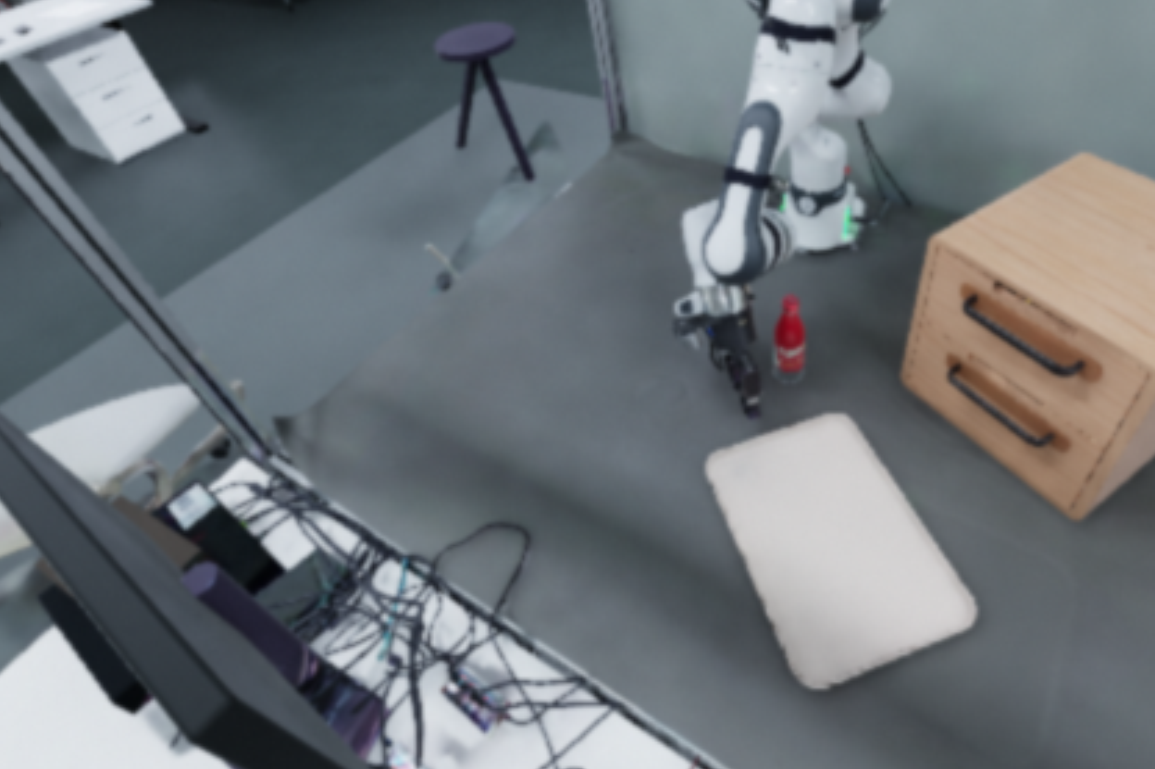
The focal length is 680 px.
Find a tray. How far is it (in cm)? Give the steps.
Pixel: (842, 606)
Edge pixels: (791, 425), (893, 660)
Size in the image = sqrt((893 - 791)^2 + (660 - 425)^2) = 256 px
Actual size ≈ 37.7 cm
Depth = focal length * actual size / size in the image = 680 * 37.7 / 256 = 100.1 cm
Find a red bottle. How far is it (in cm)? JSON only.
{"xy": [792, 359], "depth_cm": 119.8}
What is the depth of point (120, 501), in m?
1.07
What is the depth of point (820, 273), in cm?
145.6
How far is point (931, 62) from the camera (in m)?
1.38
